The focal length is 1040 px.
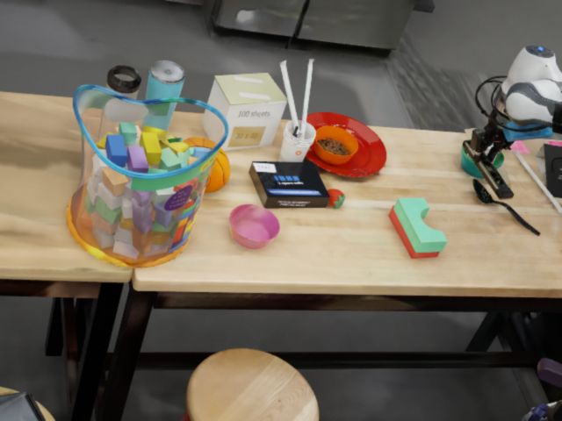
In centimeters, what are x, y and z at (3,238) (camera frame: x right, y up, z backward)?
(-59.7, -6.0, -224.3)

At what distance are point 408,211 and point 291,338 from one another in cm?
118.1

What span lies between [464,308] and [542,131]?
482mm

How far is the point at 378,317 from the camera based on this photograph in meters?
3.81

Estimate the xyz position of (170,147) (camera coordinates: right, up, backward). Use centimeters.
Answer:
(-24.5, 14.0, -231.4)

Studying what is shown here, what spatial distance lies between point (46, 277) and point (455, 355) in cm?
149.5

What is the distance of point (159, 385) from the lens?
331.0 centimetres

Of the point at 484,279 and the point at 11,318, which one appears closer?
the point at 484,279

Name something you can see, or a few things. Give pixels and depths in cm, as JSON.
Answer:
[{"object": "black spoon", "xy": [479, 190], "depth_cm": 279.3}, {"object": "wrapped straw", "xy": [308, 72], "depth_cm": 260.7}, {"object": "light green block", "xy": [431, 239], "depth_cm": 250.0}, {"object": "flat black box", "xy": [277, 182], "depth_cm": 255.7}, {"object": "spirit level", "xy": [485, 161], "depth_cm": 267.4}]

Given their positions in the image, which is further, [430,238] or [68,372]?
[68,372]

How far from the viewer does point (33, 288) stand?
227.3 centimetres

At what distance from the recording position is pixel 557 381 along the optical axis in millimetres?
1897

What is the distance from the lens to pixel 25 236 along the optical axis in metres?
2.26

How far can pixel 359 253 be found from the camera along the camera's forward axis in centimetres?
250.7

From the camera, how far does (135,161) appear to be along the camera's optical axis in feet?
7.19

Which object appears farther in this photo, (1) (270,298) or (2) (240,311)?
(2) (240,311)

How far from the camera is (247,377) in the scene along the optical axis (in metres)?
2.54

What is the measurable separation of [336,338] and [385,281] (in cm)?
124.8
